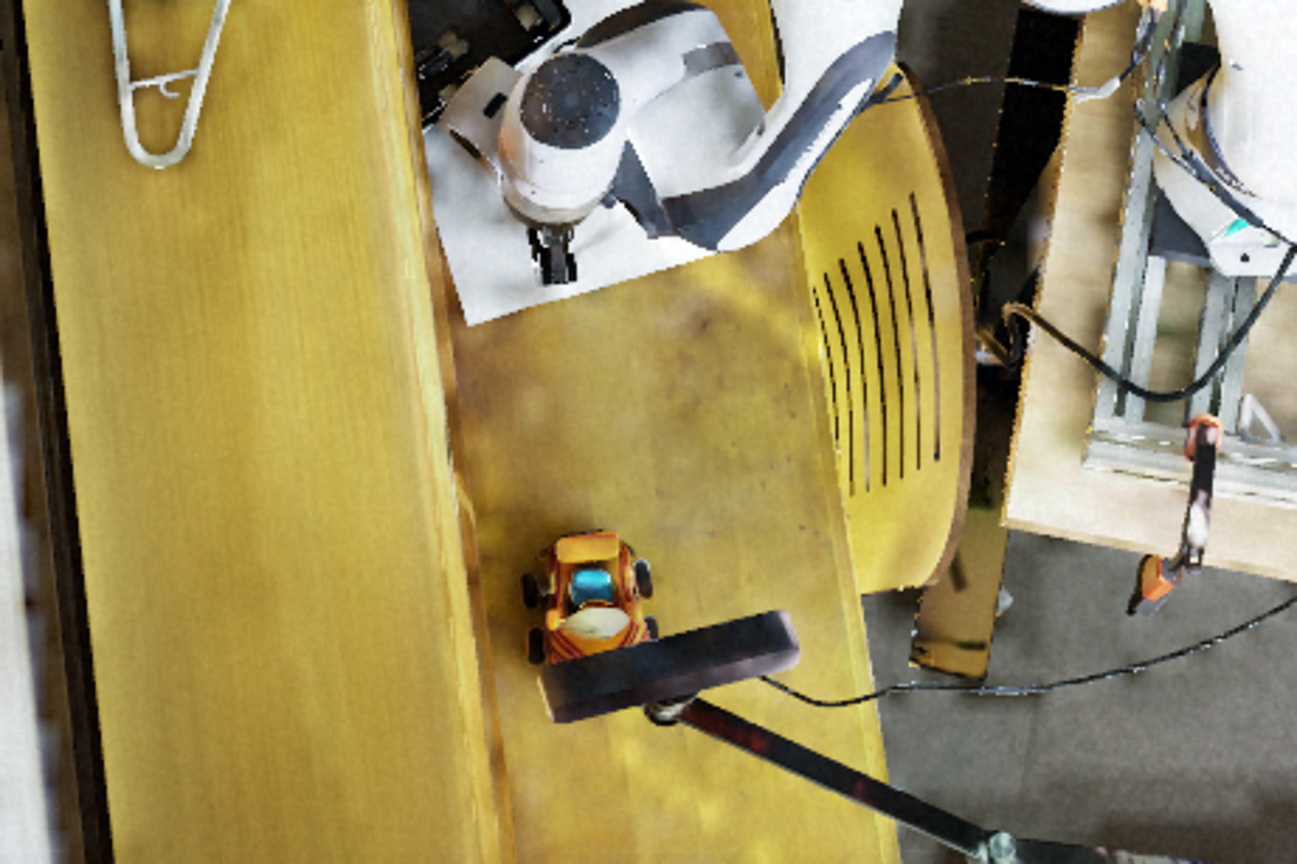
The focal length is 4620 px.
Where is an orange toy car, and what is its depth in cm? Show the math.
Pixel: (597, 612)
Edges: (523, 602), (652, 586)
Size in the image = √((652 - 523)² + (602 - 586)²) = 130 px
Actual size ≈ 9.7 cm
Distance from the camera = focal length × actual size / size in the image = 4620 × 9.7 / 130 = 344.7 cm
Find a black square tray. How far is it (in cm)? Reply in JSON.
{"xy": [488, 35], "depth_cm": 360.5}
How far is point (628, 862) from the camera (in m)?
3.44
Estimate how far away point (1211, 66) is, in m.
3.62
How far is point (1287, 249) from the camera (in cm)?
358.2
